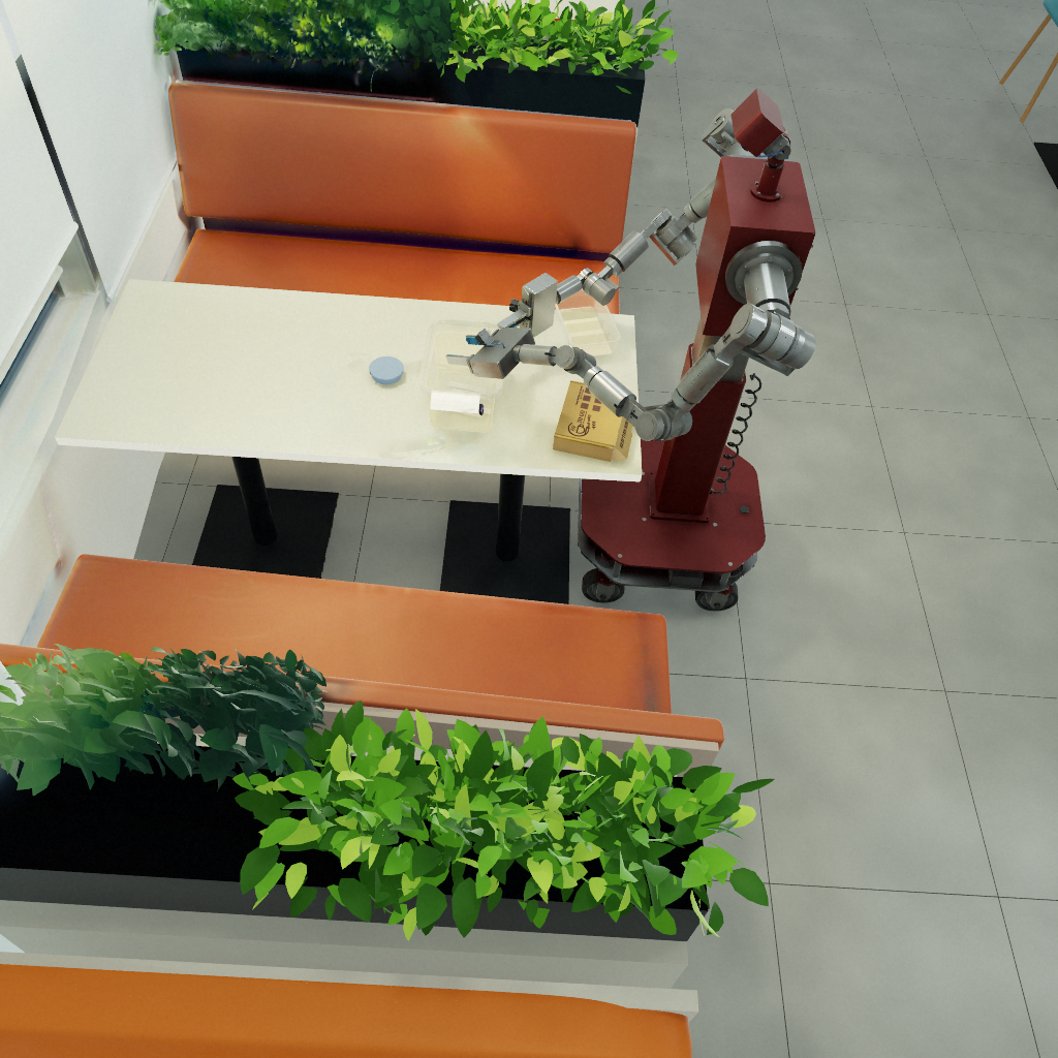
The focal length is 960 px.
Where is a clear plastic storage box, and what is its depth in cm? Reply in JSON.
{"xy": [462, 418], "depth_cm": 232.5}
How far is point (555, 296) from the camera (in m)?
2.430
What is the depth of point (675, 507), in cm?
276.1
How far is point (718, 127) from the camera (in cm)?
227.9
